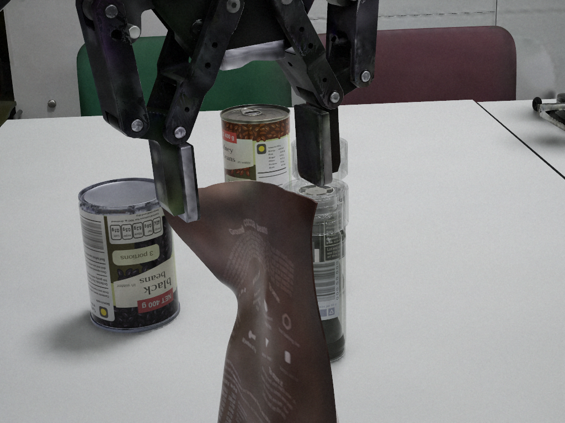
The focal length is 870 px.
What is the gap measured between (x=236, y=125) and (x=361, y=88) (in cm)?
105.9

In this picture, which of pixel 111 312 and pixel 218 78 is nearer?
pixel 111 312

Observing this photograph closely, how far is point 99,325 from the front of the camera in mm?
703

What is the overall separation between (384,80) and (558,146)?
800 millimetres

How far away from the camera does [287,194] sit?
38.0cm

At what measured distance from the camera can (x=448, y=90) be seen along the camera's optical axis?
1.932m

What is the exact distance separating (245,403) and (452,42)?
5.179 ft

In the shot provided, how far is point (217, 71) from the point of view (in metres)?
0.364

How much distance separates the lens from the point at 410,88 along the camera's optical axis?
6.333 ft

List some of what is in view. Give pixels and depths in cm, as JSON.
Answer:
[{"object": "can", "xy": [115, 261], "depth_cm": 67.4}]

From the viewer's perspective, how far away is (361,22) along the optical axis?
39.9 centimetres

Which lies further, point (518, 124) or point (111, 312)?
point (518, 124)

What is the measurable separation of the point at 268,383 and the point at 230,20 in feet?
0.565

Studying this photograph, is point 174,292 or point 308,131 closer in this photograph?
point 308,131

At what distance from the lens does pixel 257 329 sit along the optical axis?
44.2cm

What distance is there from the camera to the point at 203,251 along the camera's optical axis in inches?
19.49

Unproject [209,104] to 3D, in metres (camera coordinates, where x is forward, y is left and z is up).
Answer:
(1.969, 0.166, 0.242)

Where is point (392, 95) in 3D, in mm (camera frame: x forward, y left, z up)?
(1931, -245, 260)
